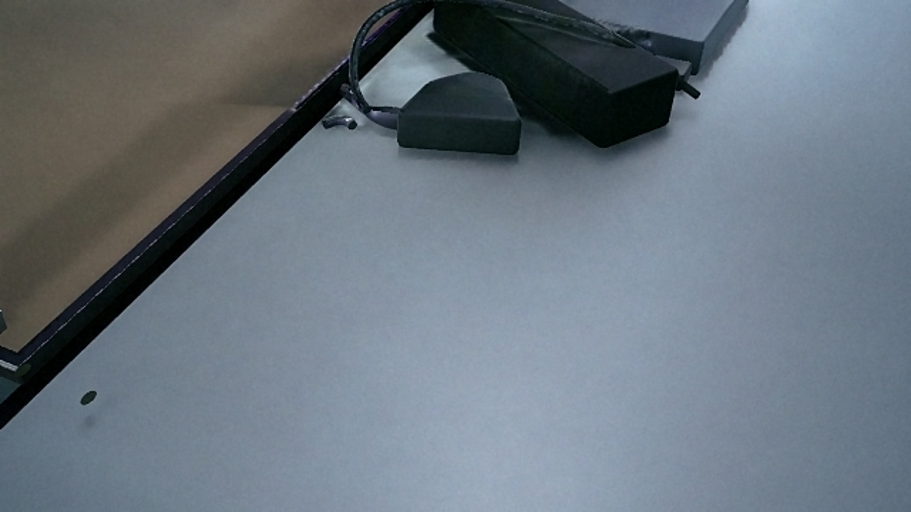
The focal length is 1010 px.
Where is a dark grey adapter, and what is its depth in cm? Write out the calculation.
Position in the image: (470, 111)
Edge pixels: (401, 107), (519, 115)
Span in pixels = √((519 - 401)² + (115 - 107)²) = 118 px
True span ≈ 7.6 cm
Distance from the camera = focal length · true span / span in pixels = 1010 · 7.6 / 118 = 65.1 cm
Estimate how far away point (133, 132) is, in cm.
64.4
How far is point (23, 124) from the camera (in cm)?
64.6
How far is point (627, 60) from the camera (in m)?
0.68
